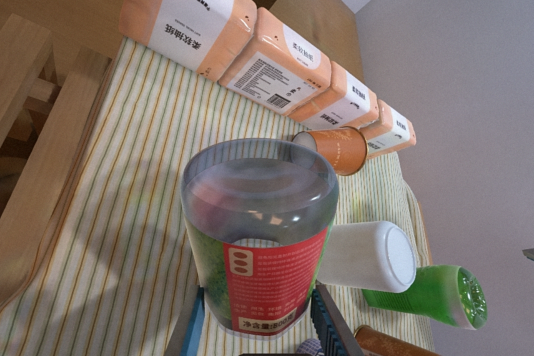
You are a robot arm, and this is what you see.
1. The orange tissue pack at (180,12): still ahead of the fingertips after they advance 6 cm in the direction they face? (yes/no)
yes
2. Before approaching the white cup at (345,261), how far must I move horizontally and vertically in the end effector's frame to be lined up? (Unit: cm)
right by 10.3 cm, then down by 3.0 cm
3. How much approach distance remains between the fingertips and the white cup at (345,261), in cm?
around 9.7 cm
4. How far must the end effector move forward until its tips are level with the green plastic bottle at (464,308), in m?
around 0.085 m
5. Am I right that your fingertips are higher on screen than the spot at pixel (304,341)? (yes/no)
yes
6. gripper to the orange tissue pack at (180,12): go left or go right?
left
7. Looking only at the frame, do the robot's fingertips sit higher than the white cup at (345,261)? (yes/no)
no
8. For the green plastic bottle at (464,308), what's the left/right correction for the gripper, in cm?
right by 22.9 cm
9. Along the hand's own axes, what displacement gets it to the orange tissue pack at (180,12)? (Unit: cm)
left by 6.7 cm, then up by 21.6 cm, then forward by 9.7 cm
